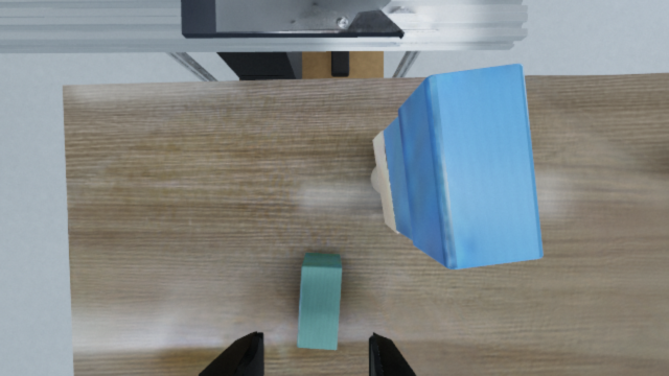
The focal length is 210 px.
Question: Which is the more faraway one, the blue block located at [466, 155] or the natural wood rectangular block located at [385, 194]?
A) the blue block B) the natural wood rectangular block
Answer: B) the natural wood rectangular block

Question: Estimate the true distance between the natural wood rectangular block located at [385, 194] and the green block located at [316, 310].
A) 4 in B) 7 in
Answer: A) 4 in

Question: How far off is the point at [537, 164] from whoever took this picture?
A) 12 in B) 7 in C) 4 in
Answer: B) 7 in

